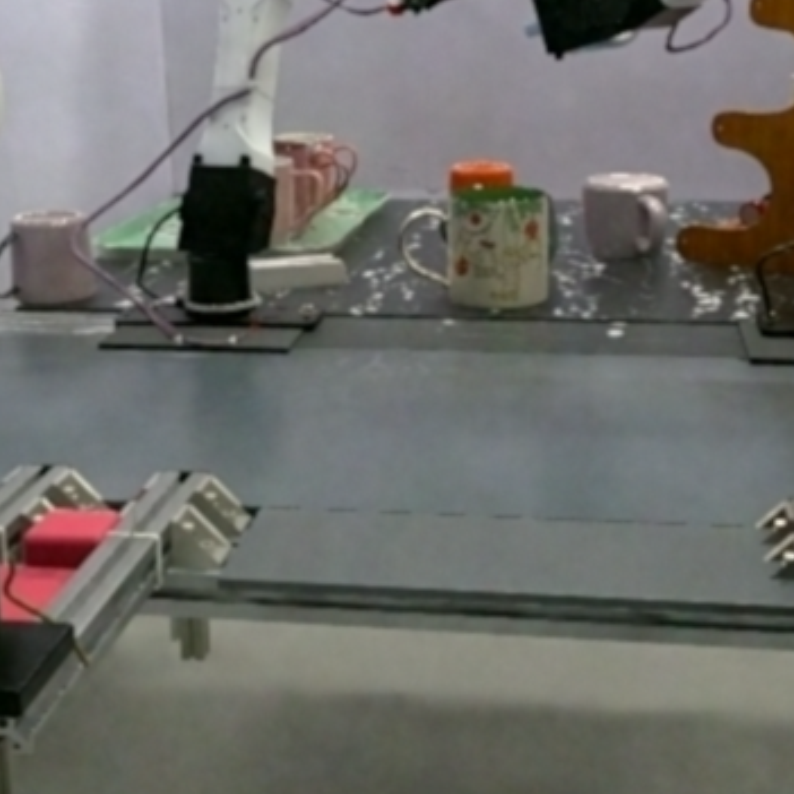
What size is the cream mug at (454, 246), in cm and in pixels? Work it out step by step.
Physical size ≈ 15.4 cm
Edges: (398, 246), (546, 246)
Size in pixels = 546 - 398 = 148 px
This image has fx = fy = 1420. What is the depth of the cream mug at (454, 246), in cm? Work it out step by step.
Depth = focal length · physical size / size in pixels = 1420 · 15.4 / 148 = 147.8 cm
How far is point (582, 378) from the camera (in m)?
1.199
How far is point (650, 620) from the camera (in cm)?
82.9
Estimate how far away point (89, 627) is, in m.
0.727
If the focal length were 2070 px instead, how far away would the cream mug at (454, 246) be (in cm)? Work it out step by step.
Depth = focal length · physical size / size in pixels = 2070 · 15.4 / 148 = 215.4 cm
